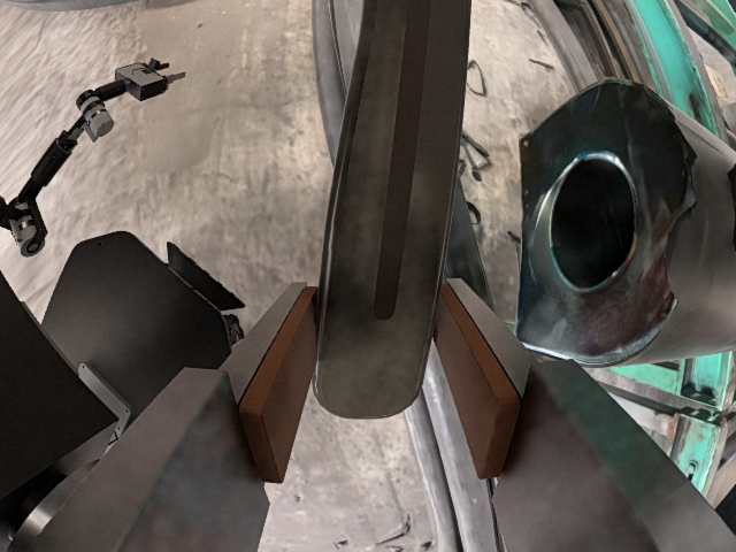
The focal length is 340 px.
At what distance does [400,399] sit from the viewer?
8.0cm

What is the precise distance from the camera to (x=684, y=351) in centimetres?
10.7

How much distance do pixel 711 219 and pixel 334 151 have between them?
86.3 centimetres

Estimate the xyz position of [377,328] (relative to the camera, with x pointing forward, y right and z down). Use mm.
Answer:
(73, 2, 12)

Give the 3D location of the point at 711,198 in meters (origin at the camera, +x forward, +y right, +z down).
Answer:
(0.070, 0.117, -0.026)

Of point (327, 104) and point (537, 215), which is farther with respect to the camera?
point (327, 104)

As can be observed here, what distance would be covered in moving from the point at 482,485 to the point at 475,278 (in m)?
0.585

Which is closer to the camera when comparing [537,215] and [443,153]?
[443,153]

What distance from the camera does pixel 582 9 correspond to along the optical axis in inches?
37.94

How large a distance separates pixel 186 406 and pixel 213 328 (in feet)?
2.091

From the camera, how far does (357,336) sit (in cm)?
7.3

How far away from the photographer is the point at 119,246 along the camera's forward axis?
1.885ft

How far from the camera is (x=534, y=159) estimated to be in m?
0.199

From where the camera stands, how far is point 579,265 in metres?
0.174

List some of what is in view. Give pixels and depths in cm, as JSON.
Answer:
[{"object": "large dark grey tube", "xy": [582, 296], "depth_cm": 14.8}]

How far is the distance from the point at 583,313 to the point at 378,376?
0.127 m

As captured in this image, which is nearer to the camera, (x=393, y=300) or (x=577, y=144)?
(x=393, y=300)

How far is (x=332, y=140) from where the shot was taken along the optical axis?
33.46 inches
